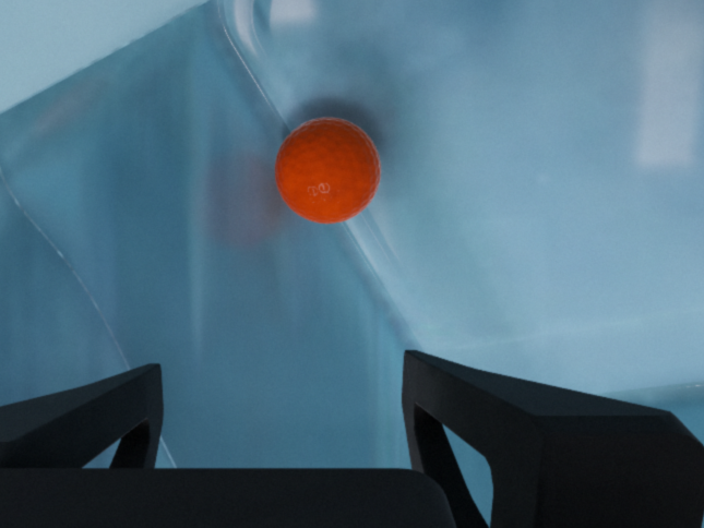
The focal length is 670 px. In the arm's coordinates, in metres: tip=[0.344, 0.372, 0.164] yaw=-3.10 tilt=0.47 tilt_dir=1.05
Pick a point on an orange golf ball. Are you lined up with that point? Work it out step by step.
Orange golf ball: at (342, 155)
Going straight down, the gripper lands at: (384, 90)
Gap right in the picture: about -0.009 m
Gap up in the picture: about -0.012 m
Picture right, in the arm's axes = (cos(yaw), sin(yaw)) = (cos(-3.10), sin(-3.10)) = (-0.999, -0.042)
Picture up, in the arm's axes = (-sin(yaw), cos(yaw)) = (0.042, -0.999)
Move = gap right * picture right + gap up * picture up = -0.009 * (-0.999, -0.042) + (-0.012) * (0.042, -0.999) = (0.008, 0.012) m
New position = tip + move = (0.344, 0.372) + (0.008, 0.012) = (0.352, 0.384) m
Length of the move = sqrt(0.008^2 + 0.012^2) = 0.014 m
Lined up (within 0.02 m)? 0.014 < 0.02, so yes
